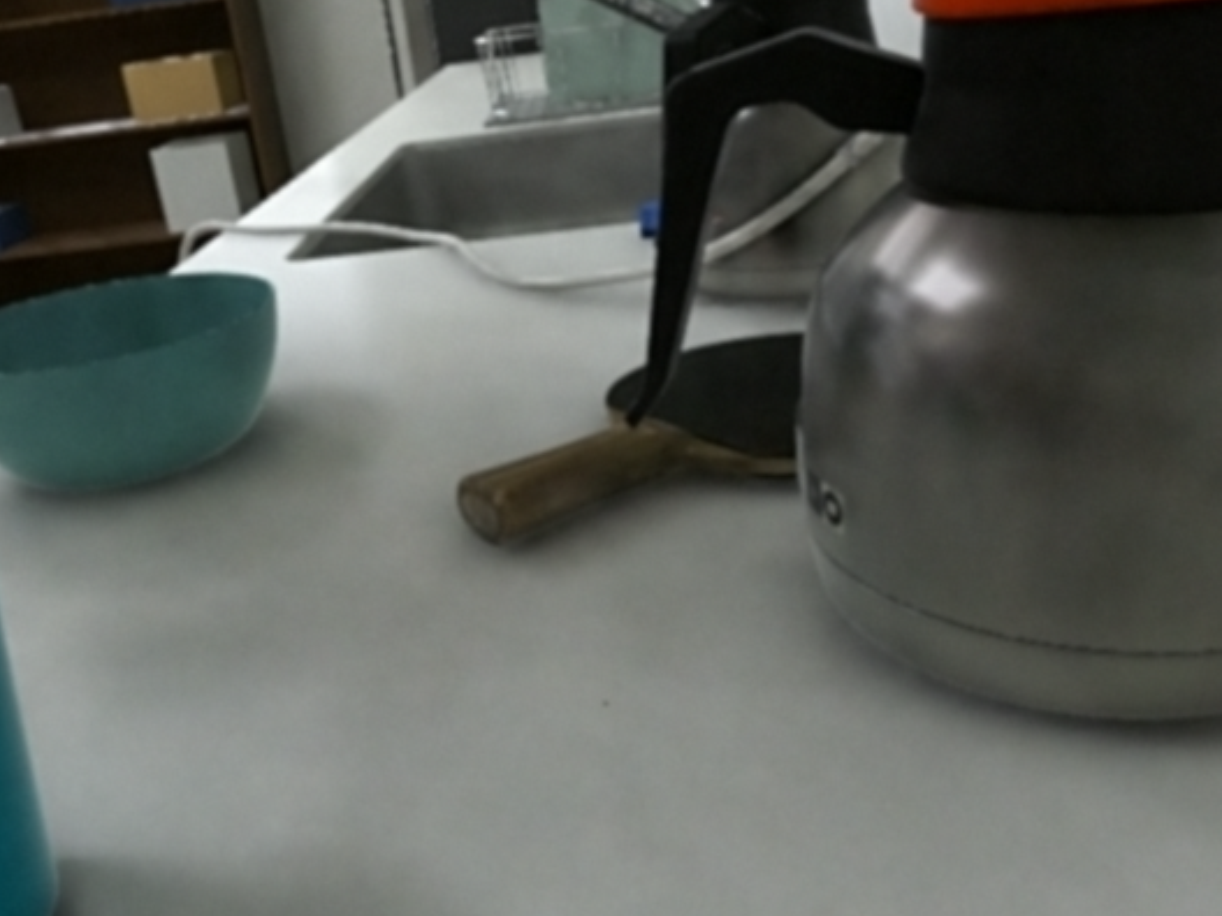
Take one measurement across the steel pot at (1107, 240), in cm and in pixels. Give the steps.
Real size ~ 17.1 cm
Opposite edges: (1001, 699), (1059, 11)
Size in pixels = sqrt((1059 - 1001)**2 + (699 - 11)**2) = 690 px
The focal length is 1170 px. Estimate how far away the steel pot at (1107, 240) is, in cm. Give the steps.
Depth = focal length * real size / size in pixels = 1170 * 17.1 / 690 = 29.0 cm
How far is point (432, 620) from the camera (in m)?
0.40
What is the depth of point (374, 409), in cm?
60.2
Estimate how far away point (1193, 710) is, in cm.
29.2
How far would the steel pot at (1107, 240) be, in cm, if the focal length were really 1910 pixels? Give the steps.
Depth = focal length * real size / size in pixels = 1910 * 17.1 / 690 = 47.3 cm
